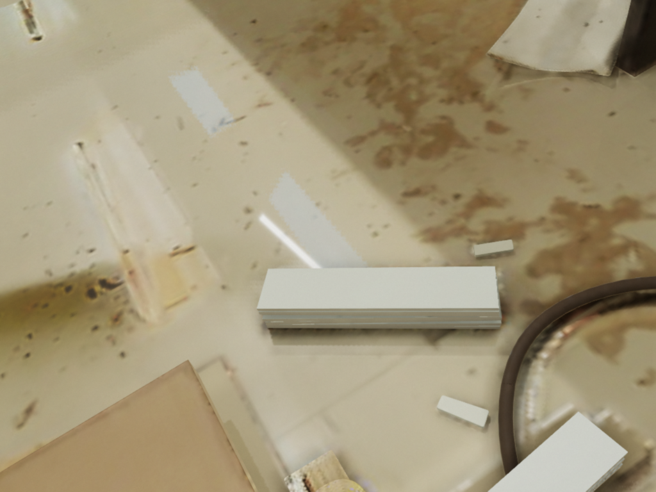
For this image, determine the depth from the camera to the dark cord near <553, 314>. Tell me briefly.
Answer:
Approximately 33.4 cm.
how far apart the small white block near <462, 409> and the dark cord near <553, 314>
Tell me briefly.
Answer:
~7.2 cm
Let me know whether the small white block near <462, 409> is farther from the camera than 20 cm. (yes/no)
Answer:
yes
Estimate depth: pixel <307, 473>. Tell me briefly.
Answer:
29.7 cm from the camera.
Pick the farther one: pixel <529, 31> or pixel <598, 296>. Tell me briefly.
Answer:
I'd go with pixel <529, 31>.
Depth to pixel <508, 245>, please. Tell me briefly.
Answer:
37.1 cm or so.
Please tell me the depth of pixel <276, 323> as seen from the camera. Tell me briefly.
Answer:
36.0 cm from the camera.
